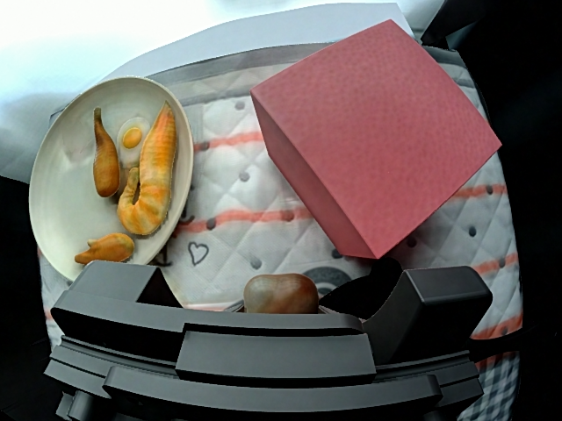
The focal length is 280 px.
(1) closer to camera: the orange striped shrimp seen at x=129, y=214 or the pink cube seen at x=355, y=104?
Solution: The pink cube, it seems.
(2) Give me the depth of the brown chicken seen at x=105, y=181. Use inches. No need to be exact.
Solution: Depth: 8 inches.
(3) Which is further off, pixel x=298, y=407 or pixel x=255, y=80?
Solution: Pixel x=255, y=80 is deeper.
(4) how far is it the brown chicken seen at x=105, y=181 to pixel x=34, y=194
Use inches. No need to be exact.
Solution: That's roughly 4 inches.
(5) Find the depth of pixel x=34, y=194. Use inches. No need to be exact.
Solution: Its depth is about 8 inches.
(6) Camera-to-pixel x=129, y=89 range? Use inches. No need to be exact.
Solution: Its depth is about 9 inches.
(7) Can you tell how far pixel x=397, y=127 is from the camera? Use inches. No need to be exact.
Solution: 5 inches.
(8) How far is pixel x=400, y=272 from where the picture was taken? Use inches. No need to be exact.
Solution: Maybe 7 inches.
